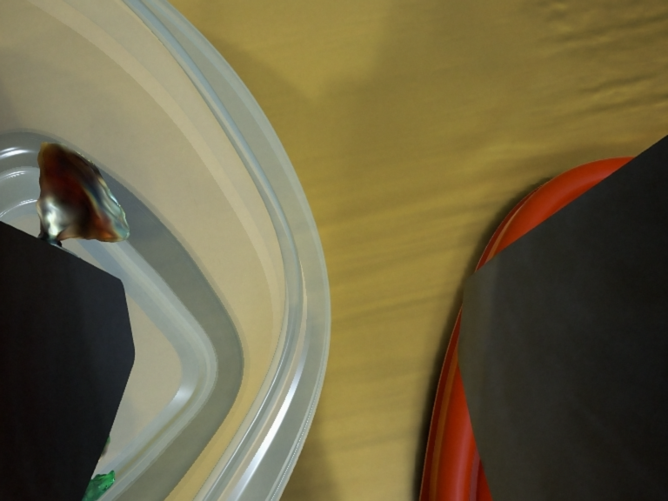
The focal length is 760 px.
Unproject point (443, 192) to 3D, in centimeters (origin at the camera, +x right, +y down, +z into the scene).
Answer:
(2.5, -1.3, 17.3)

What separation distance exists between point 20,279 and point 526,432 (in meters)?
0.043

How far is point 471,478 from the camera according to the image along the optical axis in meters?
0.152

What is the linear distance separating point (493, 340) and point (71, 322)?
0.040 meters

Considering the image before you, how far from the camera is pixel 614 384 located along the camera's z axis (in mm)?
46

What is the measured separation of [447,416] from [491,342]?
0.078m

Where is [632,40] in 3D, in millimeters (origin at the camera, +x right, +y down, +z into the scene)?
(72, -51, 184)

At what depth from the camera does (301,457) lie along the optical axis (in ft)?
0.517

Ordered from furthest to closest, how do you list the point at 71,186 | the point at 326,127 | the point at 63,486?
the point at 326,127, the point at 71,186, the point at 63,486

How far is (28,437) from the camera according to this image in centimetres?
6.3

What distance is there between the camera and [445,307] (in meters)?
0.166

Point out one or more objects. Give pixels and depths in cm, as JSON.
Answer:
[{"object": "wrapped candy", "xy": [79, 194], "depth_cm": 15.3}]

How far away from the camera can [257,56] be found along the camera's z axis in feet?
0.599

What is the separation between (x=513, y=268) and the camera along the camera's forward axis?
0.216ft

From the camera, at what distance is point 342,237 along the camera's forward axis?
6.71 inches

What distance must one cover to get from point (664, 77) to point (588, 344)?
6.04 inches

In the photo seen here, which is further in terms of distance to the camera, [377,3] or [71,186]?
[377,3]

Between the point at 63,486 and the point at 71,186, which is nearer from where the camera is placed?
the point at 63,486
